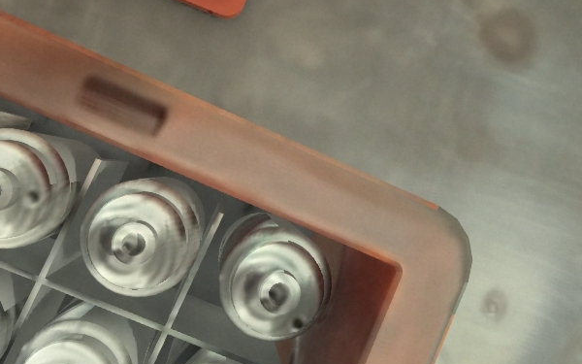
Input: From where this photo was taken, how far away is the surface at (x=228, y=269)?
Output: 22.7 centimeters
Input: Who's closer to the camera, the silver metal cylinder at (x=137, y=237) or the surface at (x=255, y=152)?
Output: the surface at (x=255, y=152)
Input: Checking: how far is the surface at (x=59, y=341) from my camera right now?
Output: 21.4 centimeters
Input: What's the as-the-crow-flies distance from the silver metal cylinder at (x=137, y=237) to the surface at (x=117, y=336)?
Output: 3.8 centimeters
